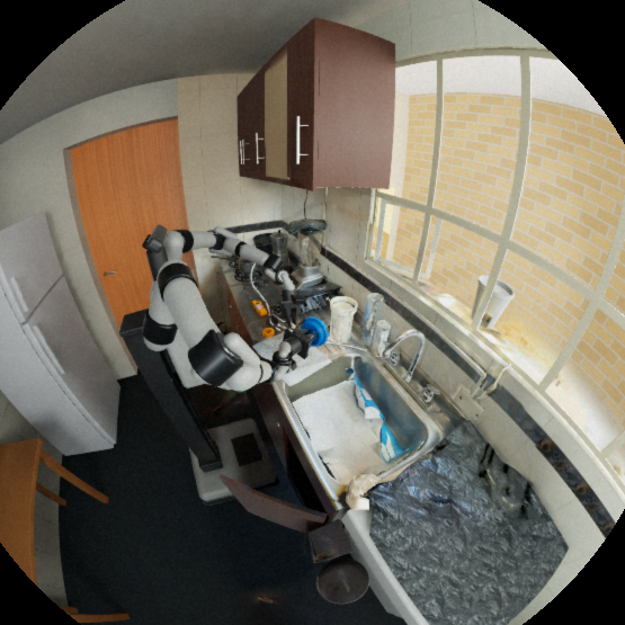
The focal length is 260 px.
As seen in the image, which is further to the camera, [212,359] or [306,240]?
[306,240]

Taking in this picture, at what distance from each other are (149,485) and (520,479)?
6.502ft

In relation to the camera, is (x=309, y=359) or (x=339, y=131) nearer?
(x=339, y=131)

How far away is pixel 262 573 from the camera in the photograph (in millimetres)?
838

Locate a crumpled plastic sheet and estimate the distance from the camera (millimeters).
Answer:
[488, 546], 376 millimeters

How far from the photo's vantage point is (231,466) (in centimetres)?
123.6

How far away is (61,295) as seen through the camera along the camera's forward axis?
3.565 feet

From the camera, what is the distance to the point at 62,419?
3.305 ft

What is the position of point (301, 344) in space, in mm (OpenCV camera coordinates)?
(-36, 100, 808)

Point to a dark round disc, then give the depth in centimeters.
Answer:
[348,580], 53.7 centimeters

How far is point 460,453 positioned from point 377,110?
112.7 cm

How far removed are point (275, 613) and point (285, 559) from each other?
358mm

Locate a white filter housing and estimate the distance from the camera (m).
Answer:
[338, 305], 1.081 m

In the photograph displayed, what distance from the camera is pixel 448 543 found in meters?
0.417

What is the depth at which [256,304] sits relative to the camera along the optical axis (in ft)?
4.277

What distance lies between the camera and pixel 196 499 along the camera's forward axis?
1173mm

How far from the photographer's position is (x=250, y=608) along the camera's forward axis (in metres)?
0.639

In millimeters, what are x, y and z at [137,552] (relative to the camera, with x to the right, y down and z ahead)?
(-1034, 1423, 766)

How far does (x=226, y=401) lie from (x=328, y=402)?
3.795 ft

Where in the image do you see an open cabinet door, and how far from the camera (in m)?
(289,506), 0.666 m

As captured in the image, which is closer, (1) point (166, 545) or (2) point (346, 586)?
(2) point (346, 586)
